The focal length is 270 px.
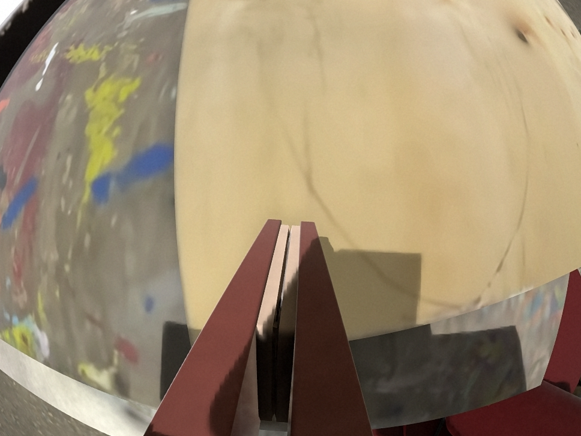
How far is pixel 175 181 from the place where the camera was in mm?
91

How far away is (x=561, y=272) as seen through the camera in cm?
8.4

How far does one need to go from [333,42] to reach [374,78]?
2.4 centimetres

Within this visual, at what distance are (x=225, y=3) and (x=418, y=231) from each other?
13.1 centimetres

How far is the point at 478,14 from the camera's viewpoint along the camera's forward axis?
0.326 feet

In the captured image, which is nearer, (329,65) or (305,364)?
(305,364)

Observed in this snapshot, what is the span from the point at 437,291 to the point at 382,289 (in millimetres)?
22

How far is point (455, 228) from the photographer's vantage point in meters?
0.087

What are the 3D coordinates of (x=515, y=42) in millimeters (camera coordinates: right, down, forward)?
(130, -103, 97)

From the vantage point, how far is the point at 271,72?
95 millimetres

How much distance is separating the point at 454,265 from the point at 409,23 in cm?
10.9

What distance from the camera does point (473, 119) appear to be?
0.092 metres

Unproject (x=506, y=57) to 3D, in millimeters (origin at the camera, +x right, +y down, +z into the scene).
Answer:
(114, -85, 96)

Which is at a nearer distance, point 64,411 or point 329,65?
point 329,65

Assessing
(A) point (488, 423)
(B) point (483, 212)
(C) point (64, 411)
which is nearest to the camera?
(B) point (483, 212)

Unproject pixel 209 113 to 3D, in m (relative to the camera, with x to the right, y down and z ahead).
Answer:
(-0.030, -0.039, 0.094)

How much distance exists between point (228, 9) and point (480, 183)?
0.133 metres

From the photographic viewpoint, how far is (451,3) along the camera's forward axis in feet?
0.328

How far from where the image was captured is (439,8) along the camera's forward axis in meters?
0.099

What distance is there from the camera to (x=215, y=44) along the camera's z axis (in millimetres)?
97

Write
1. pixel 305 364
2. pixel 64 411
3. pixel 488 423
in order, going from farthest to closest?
pixel 488 423 > pixel 64 411 > pixel 305 364

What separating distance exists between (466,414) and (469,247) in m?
0.298
